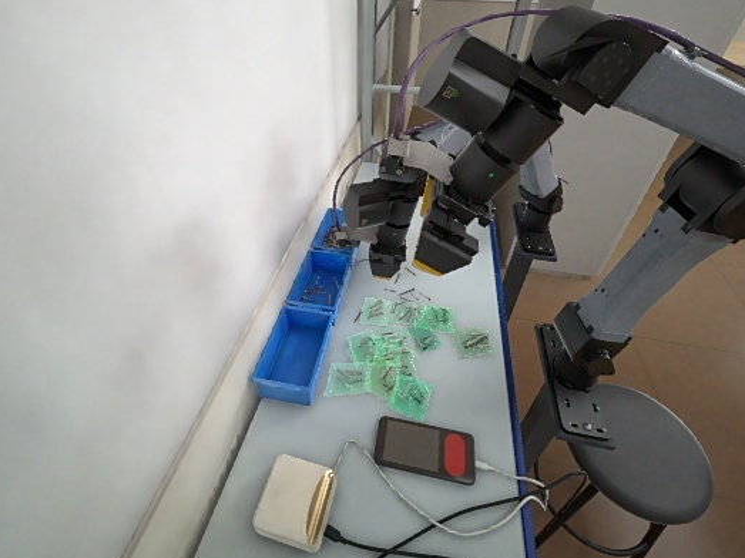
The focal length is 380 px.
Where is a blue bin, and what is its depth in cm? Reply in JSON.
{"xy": [306, 339], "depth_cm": 69.8}
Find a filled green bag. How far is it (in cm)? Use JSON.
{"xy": [482, 346], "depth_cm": 68.4}
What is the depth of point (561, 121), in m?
0.34
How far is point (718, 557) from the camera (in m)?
1.08
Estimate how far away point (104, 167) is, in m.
0.28
